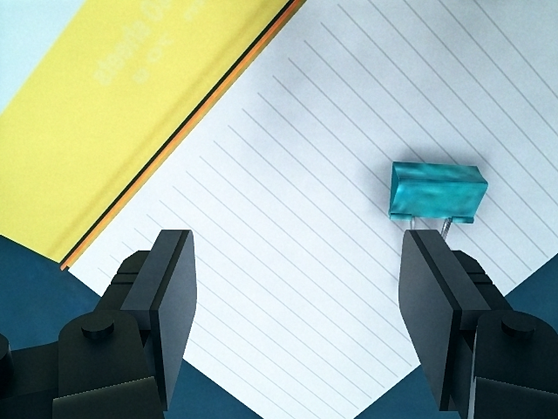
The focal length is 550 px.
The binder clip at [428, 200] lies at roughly 20 centimeters from the camera.
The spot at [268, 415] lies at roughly 25 centimeters from the camera.
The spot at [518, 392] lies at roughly 7 centimeters from the camera.
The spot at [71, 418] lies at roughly 6 centimeters from the camera.
